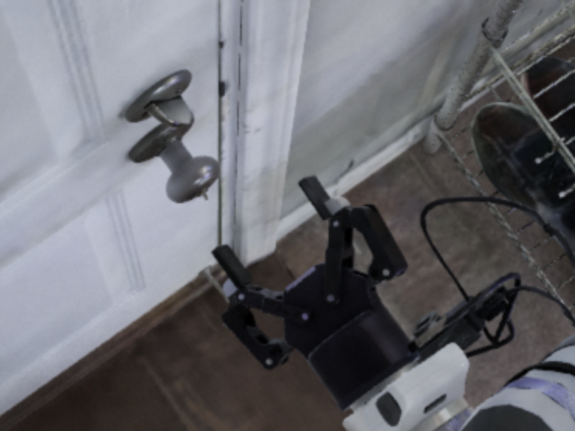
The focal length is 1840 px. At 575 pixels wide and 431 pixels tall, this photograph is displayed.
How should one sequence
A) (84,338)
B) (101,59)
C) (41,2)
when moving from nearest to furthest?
(41,2)
(101,59)
(84,338)

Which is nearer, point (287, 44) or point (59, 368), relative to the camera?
point (287, 44)

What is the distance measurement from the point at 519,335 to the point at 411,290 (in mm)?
160

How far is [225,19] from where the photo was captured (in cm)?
140.6

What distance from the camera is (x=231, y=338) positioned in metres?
2.51

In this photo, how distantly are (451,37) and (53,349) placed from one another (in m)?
0.62

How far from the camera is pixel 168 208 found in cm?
191.6

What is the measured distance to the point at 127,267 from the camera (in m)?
2.12

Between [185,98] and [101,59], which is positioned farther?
[185,98]

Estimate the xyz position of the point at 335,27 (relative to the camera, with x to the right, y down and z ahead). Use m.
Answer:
(0.043, -0.167, 1.633)

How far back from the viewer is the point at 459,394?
1.39 meters

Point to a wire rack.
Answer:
(479, 56)

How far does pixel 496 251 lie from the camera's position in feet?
8.31

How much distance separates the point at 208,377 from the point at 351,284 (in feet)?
3.65

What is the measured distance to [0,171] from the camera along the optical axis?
136.6 cm

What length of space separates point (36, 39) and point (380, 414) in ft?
1.29

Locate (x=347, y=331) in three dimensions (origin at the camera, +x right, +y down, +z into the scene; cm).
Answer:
(4.6, 8.7, 138.8)

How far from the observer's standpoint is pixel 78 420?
2.48 metres
